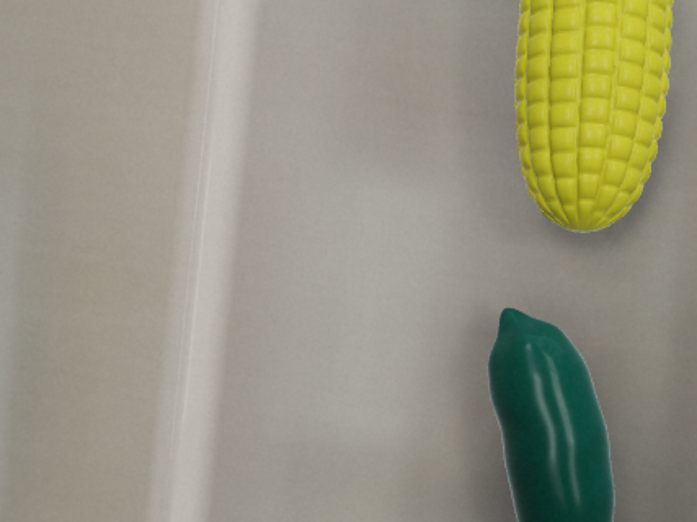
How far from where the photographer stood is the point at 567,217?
0.163 m

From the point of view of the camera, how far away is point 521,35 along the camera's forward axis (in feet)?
0.560

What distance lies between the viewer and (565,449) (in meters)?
0.158

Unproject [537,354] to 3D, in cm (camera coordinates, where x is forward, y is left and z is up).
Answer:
(16.3, -3.7, -1.8)

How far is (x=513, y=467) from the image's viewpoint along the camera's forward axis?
16.5 centimetres

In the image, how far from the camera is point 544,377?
0.161 m

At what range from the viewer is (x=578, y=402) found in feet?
0.528

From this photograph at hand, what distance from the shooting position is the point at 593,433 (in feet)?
0.526

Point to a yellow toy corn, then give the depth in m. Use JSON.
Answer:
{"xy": [612, 7], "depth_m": 0.157}

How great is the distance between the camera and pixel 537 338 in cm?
16.5
